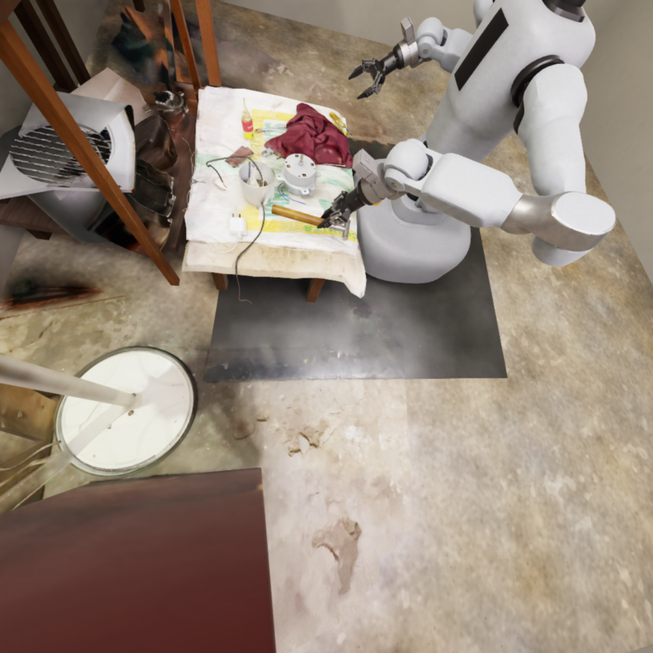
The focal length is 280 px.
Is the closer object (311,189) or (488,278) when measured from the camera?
(311,189)

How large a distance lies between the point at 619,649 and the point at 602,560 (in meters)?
0.260

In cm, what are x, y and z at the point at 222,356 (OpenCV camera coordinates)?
(-39.4, 11.4, 105.5)

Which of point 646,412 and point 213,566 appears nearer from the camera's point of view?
point 213,566

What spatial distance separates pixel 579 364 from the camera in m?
1.429

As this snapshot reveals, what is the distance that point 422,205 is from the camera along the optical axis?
102.9cm

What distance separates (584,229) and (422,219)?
0.695 meters

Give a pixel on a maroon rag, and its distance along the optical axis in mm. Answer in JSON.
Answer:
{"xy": [332, 148], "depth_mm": 1049}

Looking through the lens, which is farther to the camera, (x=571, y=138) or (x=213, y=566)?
(x=571, y=138)

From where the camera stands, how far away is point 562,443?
124.9 centimetres

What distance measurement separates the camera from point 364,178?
662 mm

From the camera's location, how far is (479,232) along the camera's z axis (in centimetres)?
160.0

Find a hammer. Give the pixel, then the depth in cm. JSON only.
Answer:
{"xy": [303, 216], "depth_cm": 82.8}

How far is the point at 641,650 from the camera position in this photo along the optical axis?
1015mm

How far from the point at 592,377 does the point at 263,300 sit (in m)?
1.671

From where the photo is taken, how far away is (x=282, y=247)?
887 millimetres

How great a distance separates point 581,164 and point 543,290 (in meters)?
1.246

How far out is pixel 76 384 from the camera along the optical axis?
618mm

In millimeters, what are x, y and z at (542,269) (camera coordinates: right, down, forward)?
(1248, -330, 1613)
